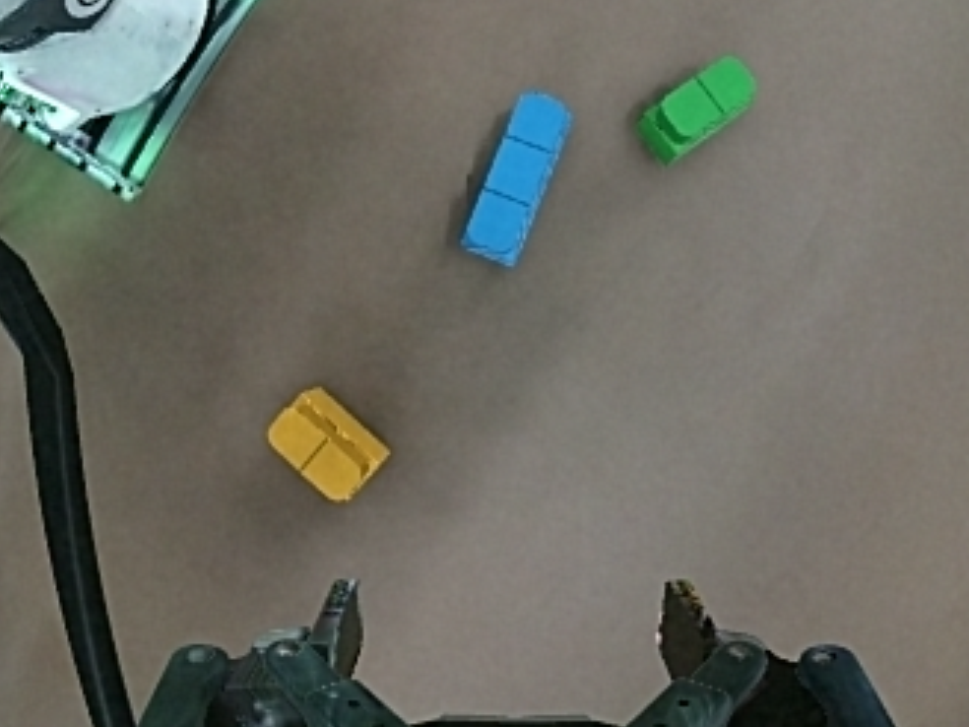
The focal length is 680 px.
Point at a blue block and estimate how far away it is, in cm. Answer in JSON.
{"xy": [500, 217], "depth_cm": 36.2}
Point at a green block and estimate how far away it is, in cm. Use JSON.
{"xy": [683, 128], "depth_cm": 35.8}
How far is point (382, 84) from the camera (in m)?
0.419
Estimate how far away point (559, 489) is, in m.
0.423
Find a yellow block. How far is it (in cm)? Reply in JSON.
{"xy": [320, 427], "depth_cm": 37.3}
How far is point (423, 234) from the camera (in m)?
0.421
